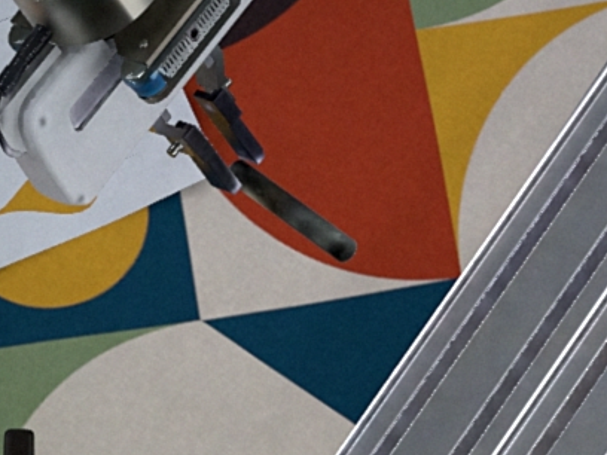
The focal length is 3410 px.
Please verify whether the lens is less than 4 m from the surface at (x=198, y=192).
yes

Less than 3 m between the lens and the surface at (x=106, y=33)?
yes

From this vantage point, how far off is the dark bar seen at (x=274, y=201)? Reply in plain English.
That's 1.99 m.

How far does the camera sit from the surface at (x=527, y=448)? Reply in plain English.
2.11 m.

Report the depth value at the surface at (x=125, y=142). Reply in plain English.
I'd estimate 1.91 m.

If I'm looking through this camera, how far away is the surface at (x=409, y=443)? Reply in plain English.
2.11 m.

Tell me how far into the scene the surface at (x=351, y=265) sits, measured from the camera. Reply in plain English.
2.13 m from the camera.

Not the pixel distance, the real one: how far is the surface at (x=527, y=448) from the dark bar seen at (x=274, y=201)? Reply in plain English.
Estimated: 0.25 m.

